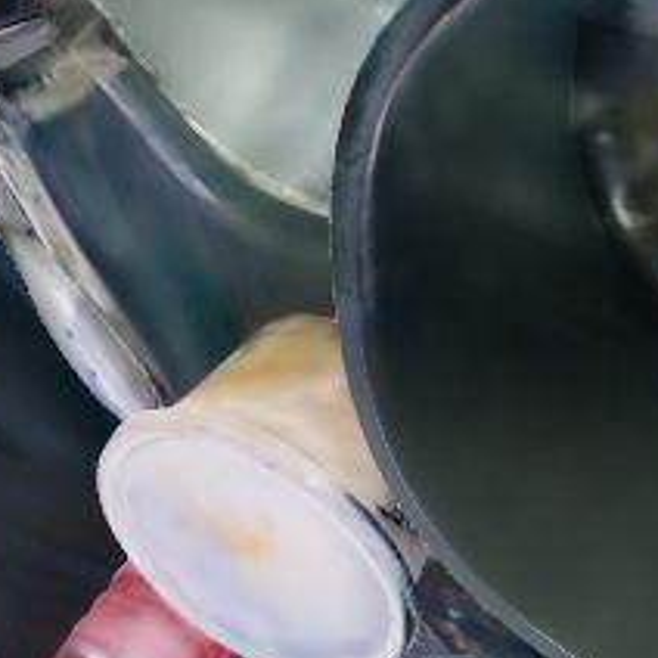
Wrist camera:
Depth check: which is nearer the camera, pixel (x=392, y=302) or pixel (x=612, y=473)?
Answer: pixel (x=392, y=302)
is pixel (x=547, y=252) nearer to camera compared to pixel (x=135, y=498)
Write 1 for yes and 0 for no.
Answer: 1
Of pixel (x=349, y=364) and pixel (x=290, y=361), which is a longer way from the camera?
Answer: pixel (x=290, y=361)
